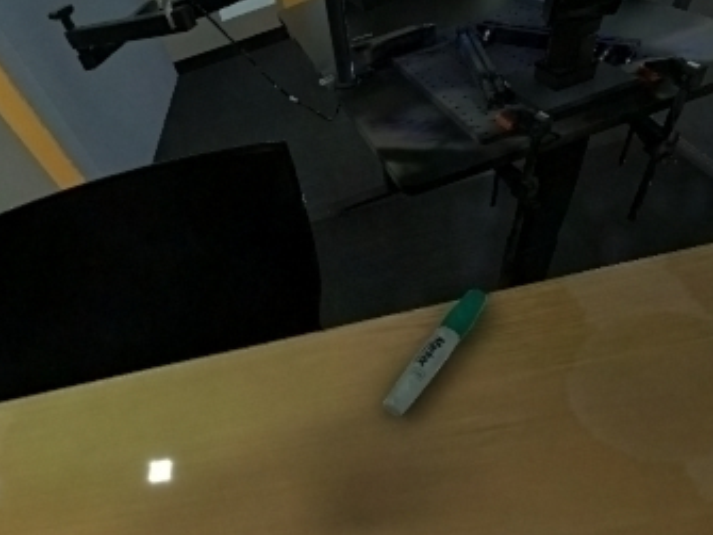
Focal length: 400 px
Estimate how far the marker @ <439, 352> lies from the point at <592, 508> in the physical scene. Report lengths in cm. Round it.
Roughly 14 cm
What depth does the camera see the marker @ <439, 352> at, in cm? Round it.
Roughly 32 cm
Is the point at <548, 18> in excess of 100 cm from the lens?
No
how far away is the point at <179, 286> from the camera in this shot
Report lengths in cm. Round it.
Roughly 42 cm
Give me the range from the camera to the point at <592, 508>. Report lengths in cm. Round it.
Roughly 24 cm
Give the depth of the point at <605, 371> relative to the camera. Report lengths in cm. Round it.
Roughly 31 cm
